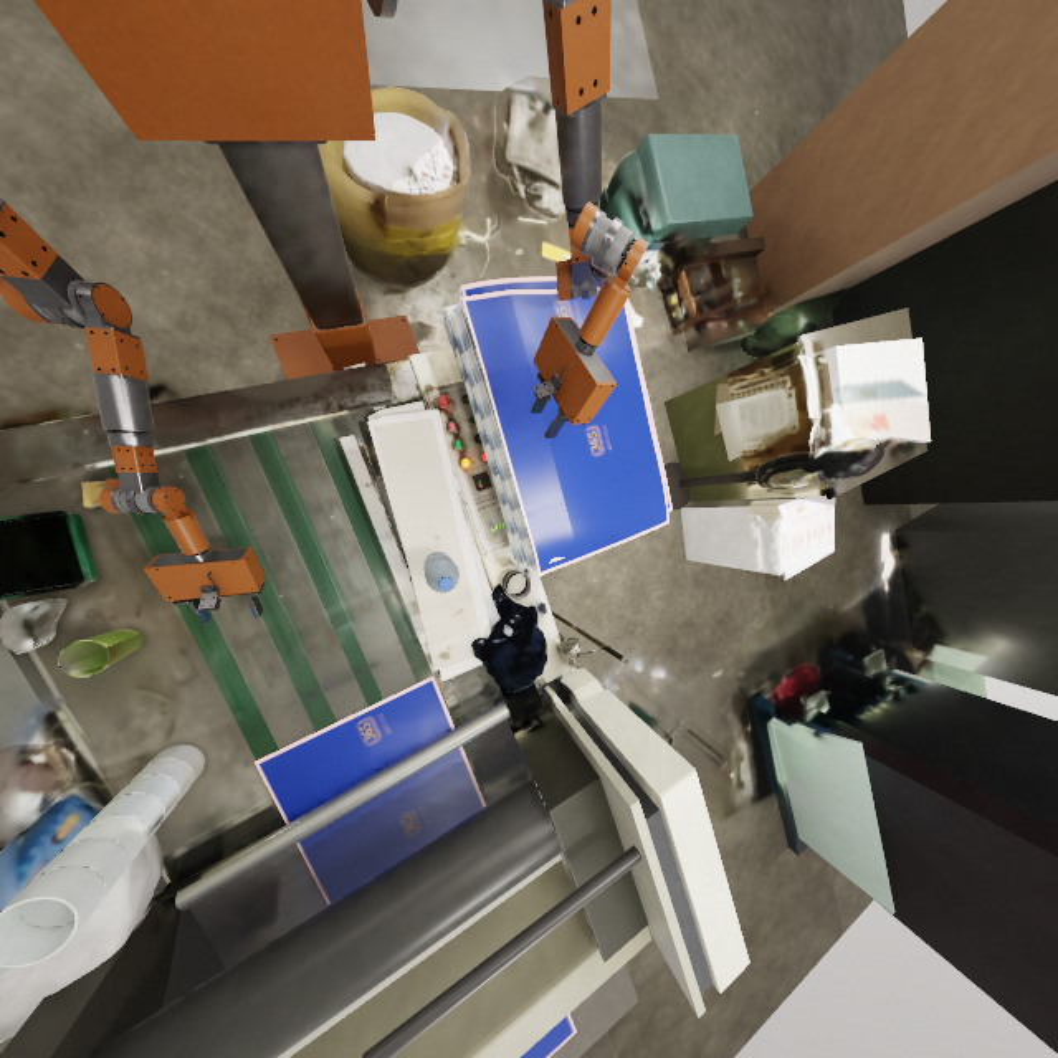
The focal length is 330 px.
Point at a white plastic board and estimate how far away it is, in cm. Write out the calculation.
Pixel: (399, 445)
Edge pixels: (399, 415), (467, 659)
Size in pixels = √((467 - 399)² + (659 - 415)²) = 253 px
Actual size ≈ 73.9 cm
Depth = focal length · actual size / size in pixels = 330 · 73.9 / 253 = 96.4 cm
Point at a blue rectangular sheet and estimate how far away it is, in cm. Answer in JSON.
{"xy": [376, 733], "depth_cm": 96.3}
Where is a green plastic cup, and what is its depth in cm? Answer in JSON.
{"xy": [75, 660], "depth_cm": 68.7}
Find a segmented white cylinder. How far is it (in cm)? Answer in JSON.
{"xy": [78, 855], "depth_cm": 56.6}
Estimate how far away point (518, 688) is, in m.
1.021
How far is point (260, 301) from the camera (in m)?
1.550
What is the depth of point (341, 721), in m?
0.932
